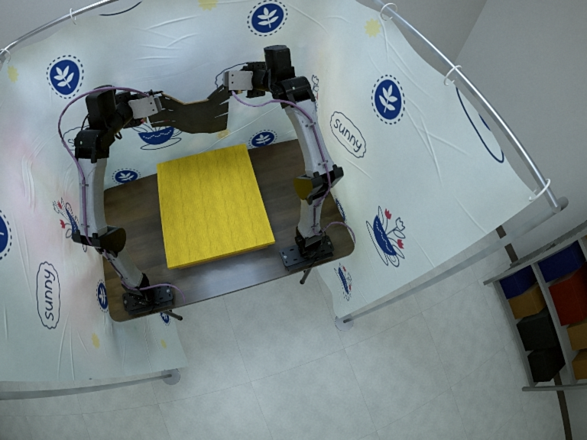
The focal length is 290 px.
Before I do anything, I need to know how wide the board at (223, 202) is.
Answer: 15.3 in
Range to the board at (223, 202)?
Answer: 41.6 in
